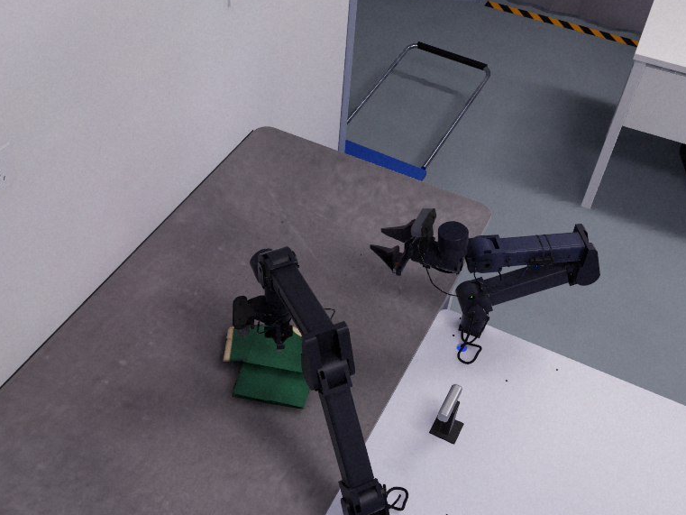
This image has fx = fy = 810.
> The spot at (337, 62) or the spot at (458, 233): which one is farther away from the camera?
The spot at (337, 62).
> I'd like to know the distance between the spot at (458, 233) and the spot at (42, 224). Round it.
0.9 meters.
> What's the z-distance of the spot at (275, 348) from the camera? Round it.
1.9 meters.
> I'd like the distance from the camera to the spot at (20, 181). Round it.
1.6 meters.
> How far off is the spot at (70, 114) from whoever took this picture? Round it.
1.7 meters.
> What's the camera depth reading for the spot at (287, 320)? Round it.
1.7 meters.
